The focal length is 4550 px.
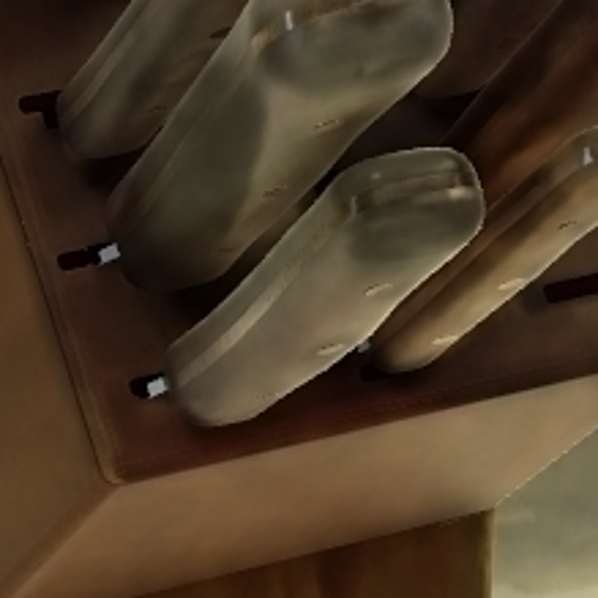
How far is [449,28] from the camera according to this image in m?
0.65

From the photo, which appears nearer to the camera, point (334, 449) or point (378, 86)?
point (378, 86)

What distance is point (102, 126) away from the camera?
745mm

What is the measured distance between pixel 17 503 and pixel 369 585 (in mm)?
102

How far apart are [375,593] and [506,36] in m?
0.15

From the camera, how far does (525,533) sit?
1.01 metres

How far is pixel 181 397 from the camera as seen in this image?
0.74 meters

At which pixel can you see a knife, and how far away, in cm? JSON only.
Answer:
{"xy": [394, 225], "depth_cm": 66.6}

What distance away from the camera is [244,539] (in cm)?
82.1

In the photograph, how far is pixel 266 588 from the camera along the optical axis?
85.2cm

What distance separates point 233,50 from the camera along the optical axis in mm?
664

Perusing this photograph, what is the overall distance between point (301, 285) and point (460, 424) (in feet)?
0.34

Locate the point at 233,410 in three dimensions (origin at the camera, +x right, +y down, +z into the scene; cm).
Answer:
(-1.1, 1.8, 74.0)

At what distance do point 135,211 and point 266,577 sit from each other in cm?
13.2

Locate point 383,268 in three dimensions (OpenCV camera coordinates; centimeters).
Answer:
(1.3, -0.4, 67.5)

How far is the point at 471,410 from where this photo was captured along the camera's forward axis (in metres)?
0.78
